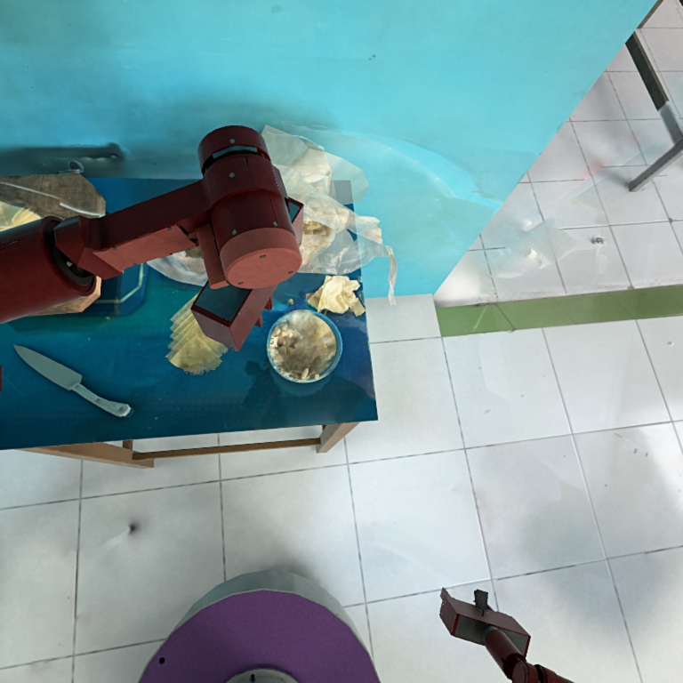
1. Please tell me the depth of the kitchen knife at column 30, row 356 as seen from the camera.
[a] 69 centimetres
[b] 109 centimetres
[a]
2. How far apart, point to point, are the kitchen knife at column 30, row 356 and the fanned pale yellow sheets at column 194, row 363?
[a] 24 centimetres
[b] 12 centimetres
[a]
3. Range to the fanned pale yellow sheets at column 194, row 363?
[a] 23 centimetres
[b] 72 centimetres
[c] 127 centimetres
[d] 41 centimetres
[b]
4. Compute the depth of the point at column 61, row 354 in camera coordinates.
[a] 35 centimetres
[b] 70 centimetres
[b]
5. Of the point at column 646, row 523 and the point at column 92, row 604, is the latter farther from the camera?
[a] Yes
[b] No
[b]
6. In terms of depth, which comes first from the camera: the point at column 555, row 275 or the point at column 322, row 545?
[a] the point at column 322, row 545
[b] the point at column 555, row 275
[a]
